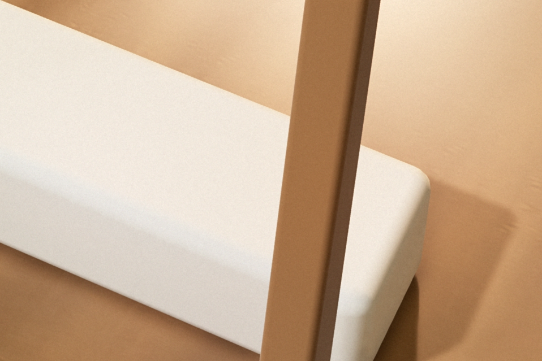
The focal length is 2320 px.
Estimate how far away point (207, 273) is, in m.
1.092
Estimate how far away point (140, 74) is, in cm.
114.6
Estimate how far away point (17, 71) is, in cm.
114.2
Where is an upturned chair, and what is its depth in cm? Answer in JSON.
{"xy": [351, 47], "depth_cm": 68.6}
